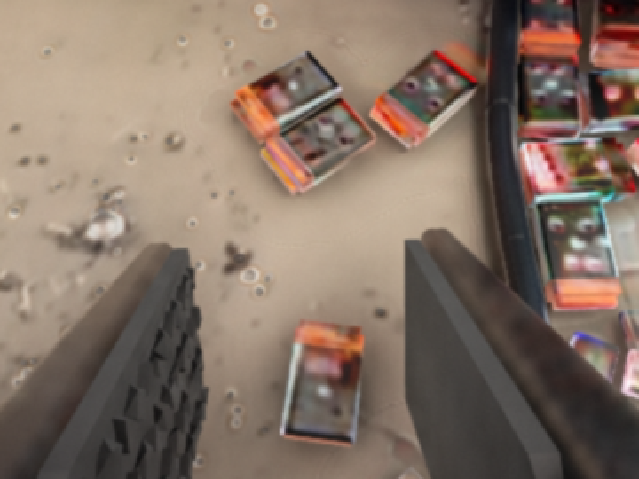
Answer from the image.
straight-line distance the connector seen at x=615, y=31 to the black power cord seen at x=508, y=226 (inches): 2
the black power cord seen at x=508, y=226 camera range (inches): 5
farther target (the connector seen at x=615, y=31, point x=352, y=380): connector seen at x=615, y=31
